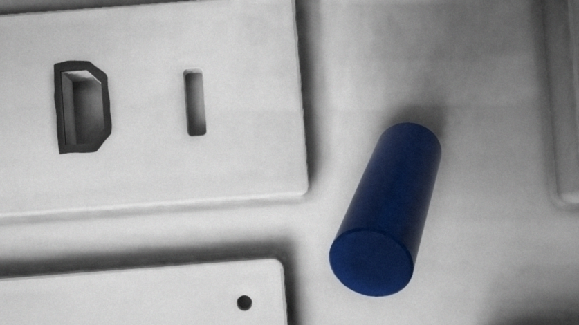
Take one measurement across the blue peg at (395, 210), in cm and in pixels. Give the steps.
True size: about 1.5 cm
Opposite edges: (351, 199), (426, 218)
Size in pixels = sqrt((426 - 351)^2 + (218 - 199)^2) = 77 px
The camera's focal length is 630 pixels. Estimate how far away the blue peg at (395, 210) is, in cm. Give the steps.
Depth = focal length * true size / size in pixels = 630 * 1.5 / 77 = 12.3 cm
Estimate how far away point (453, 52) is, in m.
0.17
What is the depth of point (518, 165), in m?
0.16
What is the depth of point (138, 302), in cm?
15.5
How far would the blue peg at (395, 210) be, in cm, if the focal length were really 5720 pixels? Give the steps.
Depth = focal length * true size / size in pixels = 5720 * 1.5 / 77 = 111.4 cm
